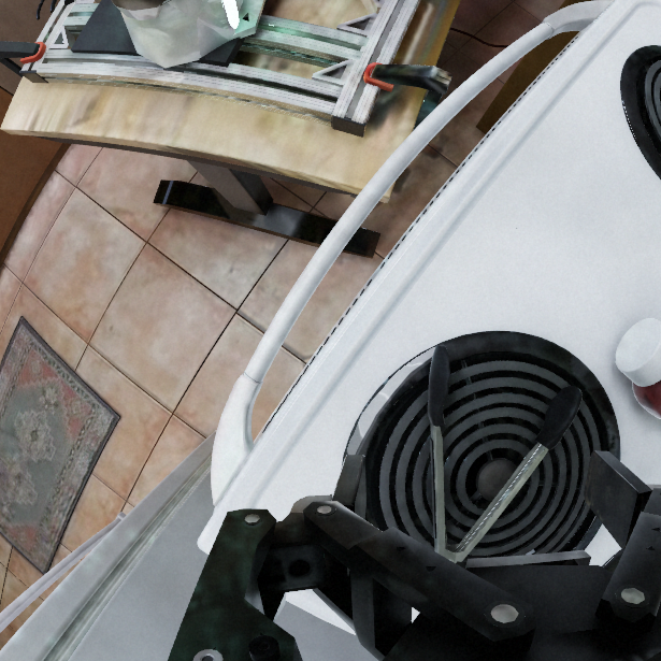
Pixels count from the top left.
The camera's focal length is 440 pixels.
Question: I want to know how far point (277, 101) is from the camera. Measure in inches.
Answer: around 17.3 inches

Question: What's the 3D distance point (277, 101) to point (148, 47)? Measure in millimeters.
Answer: around 171 millimeters

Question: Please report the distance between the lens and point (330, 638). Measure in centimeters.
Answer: around 59.2 centimeters

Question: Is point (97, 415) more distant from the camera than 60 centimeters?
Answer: yes

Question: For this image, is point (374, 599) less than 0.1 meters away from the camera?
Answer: yes

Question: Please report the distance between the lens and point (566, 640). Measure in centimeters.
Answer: around 5.4 centimeters

